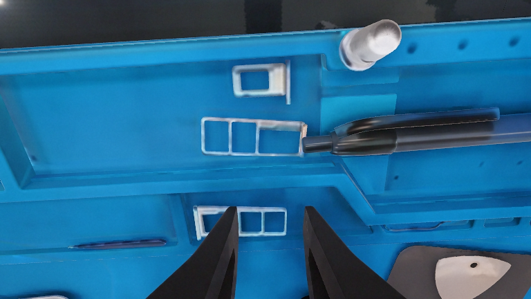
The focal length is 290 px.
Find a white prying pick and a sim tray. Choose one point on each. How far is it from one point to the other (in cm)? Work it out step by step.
White prying pick: at (453, 284), depth ≈ 13.2 cm
Sim tray: at (263, 212), depth ≈ 11.6 cm
Gap across the image ≈ 9.5 cm
Depth gap = 13.2 − 11.6 = 1.6 cm
Straight-line distance = √(gap across the image² + depth gap²) = √(9.5² + 1.6²) = 9.6 cm
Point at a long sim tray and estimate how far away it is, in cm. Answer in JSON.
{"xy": [272, 122], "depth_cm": 10.1}
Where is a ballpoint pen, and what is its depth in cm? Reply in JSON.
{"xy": [492, 129], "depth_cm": 9.3}
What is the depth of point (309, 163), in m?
0.107
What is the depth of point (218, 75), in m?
0.096
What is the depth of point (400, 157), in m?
0.109
